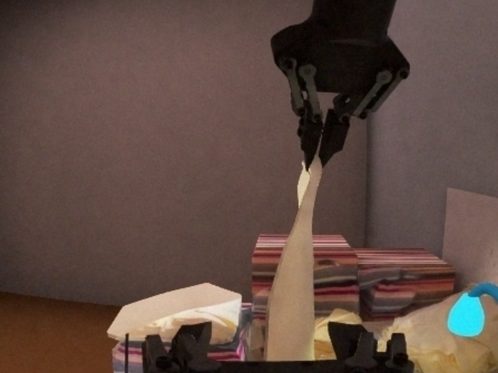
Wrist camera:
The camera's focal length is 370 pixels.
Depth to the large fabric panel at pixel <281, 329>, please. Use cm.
about 24.4 cm
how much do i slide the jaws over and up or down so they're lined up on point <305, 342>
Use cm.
3.7 cm right, 4.3 cm down
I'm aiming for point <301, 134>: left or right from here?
right
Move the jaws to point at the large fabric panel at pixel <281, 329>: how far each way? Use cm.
0.9 cm right, 0.8 cm down
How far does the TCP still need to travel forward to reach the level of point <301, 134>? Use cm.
about 5.1 cm
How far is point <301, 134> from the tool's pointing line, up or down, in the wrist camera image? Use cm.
13.2 cm up
